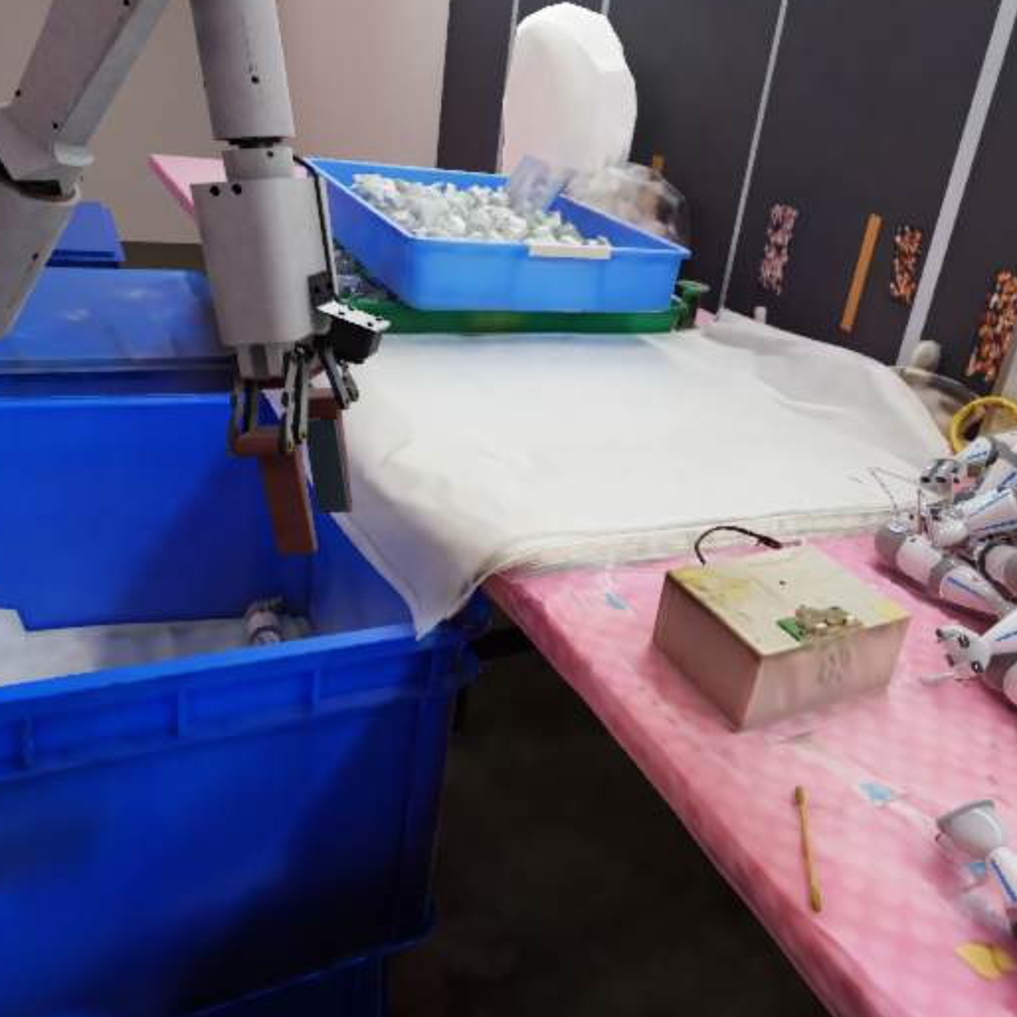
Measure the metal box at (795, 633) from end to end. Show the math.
Physical size: about 15.0 cm
Edge pixels: (667, 658), (910, 612)
Apparent size = sqrt((910 - 667)^2 + (658 - 612)^2) = 247 px
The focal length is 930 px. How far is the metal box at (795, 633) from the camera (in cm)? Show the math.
Distance from the camera = focal length * physical size / apparent size = 930 * 15.0 / 247 = 56.5 cm
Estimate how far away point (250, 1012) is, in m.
0.834
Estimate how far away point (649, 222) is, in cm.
139.8
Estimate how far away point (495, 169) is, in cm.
200.9
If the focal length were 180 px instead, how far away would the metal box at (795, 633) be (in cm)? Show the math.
Distance from the camera = focal length * physical size / apparent size = 180 * 15.0 / 247 = 10.9 cm
